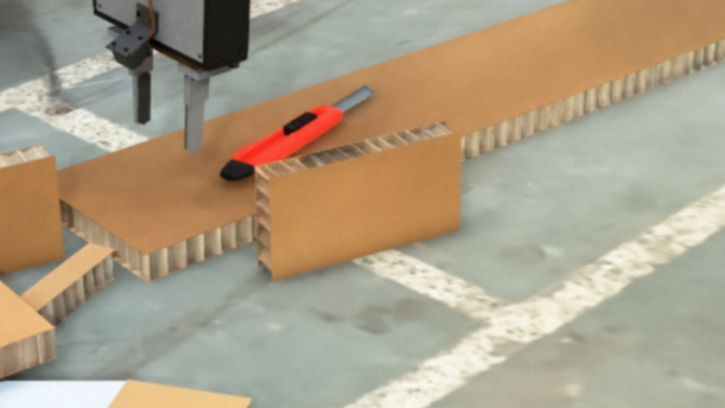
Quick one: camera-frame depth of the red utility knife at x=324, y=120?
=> about 1.73 metres
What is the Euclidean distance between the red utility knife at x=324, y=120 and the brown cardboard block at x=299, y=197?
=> about 0.21 metres
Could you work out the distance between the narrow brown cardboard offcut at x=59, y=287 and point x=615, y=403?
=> about 0.44 metres
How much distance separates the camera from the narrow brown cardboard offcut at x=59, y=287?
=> about 1.49 metres
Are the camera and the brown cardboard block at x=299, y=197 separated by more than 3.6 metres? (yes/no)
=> no
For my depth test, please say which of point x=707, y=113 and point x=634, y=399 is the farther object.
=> point x=707, y=113
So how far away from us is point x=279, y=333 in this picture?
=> about 1.48 metres
